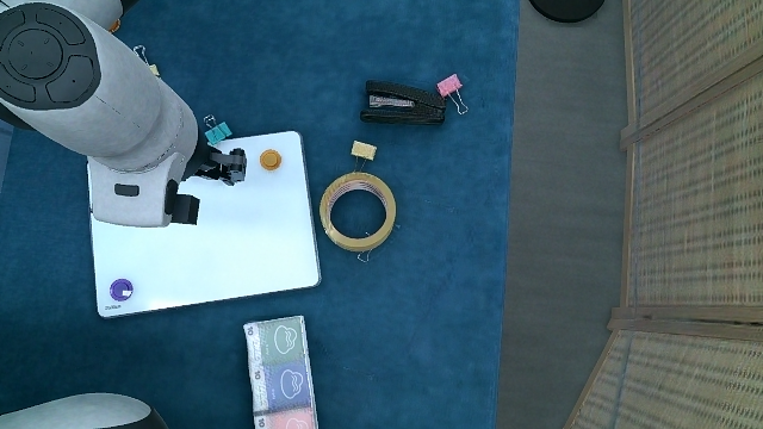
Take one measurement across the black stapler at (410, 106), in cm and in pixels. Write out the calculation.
Physical size ≈ 10.7 cm
Opposite edges: (369, 101), (444, 111)
Size in pixels = √((444 − 369)² + (111 − 101)²) = 76 px
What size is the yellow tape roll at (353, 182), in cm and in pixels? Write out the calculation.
Physical size ≈ 10.3 cm
Opposite edges: (357, 173), (357, 251)
Size in pixels = 251 − 173 = 78 px
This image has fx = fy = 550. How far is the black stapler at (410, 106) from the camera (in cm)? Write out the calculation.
Depth = focal length × physical size ÷ size in pixels = 550 × 10.7 ÷ 76 = 77.4 cm
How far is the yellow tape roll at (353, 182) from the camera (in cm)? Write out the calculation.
Depth = focal length × physical size ÷ size in pixels = 550 × 10.3 ÷ 78 = 72.6 cm
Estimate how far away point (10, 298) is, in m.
0.73
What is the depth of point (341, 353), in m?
0.74
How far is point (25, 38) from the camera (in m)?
0.34
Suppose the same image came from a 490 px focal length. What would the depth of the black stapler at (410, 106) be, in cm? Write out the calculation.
Depth = focal length × physical size ÷ size in pixels = 490 × 10.7 ÷ 76 = 69.0 cm
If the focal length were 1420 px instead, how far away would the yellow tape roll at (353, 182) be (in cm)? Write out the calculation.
Depth = focal length × physical size ÷ size in pixels = 1420 × 10.3 ÷ 78 = 187.5 cm
